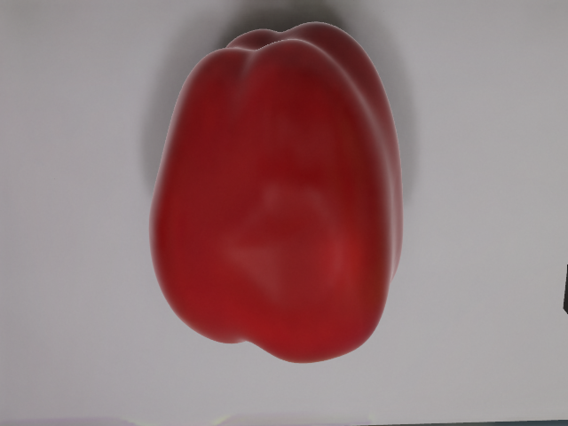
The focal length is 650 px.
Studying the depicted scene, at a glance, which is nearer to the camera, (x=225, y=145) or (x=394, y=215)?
(x=225, y=145)

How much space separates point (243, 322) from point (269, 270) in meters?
0.02

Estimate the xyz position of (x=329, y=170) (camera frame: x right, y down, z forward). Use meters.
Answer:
(0.012, -0.011, 0.166)

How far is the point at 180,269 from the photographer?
0.18 metres

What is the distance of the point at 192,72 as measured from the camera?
0.603ft

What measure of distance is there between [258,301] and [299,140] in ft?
0.15

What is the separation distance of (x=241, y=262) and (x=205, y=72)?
0.05 metres

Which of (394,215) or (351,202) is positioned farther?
(394,215)

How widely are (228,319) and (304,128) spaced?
0.06m

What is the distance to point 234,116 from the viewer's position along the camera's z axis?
168 mm

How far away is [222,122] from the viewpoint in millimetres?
170

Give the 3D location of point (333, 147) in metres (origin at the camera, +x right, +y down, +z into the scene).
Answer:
(0.013, -0.017, 0.165)

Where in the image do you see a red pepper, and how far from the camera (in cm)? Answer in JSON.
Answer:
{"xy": [253, 151], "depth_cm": 16.5}

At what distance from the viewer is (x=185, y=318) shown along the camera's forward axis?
7.51 inches

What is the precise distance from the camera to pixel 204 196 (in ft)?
0.56

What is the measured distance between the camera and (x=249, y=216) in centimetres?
16.9

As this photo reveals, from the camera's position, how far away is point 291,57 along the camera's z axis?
6.59 inches
